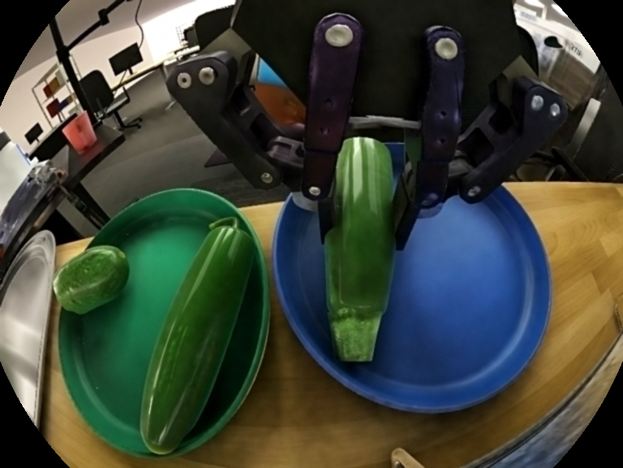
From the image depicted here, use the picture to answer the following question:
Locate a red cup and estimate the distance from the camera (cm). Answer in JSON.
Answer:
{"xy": [79, 126], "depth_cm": 29.8}

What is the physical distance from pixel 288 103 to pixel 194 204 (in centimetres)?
169.1

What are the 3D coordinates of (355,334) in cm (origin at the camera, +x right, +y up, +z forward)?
(1.8, -4.1, 8.9)

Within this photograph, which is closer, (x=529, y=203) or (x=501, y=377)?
(x=501, y=377)

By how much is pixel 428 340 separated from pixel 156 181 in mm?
1931

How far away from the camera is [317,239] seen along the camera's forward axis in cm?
14.5

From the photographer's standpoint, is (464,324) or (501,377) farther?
(464,324)

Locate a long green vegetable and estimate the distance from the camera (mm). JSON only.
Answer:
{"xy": [224, 257], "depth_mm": 100}

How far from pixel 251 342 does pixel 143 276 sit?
0.099 metres

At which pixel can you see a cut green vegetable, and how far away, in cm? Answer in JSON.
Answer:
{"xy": [365, 170], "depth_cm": 12.0}

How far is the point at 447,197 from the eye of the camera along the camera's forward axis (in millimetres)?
86

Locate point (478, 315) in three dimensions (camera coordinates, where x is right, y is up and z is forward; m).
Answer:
(0.097, -0.047, 0.105)

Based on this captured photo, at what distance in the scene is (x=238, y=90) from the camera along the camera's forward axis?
0.242 ft

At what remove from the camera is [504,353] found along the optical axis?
8.7 cm

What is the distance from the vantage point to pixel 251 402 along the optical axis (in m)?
0.094

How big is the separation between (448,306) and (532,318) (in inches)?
2.51

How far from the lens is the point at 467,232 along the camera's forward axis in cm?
13.8

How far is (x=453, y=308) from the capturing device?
110 millimetres

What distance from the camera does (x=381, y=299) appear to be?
9.4 centimetres

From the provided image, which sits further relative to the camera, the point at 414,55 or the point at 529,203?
the point at 529,203
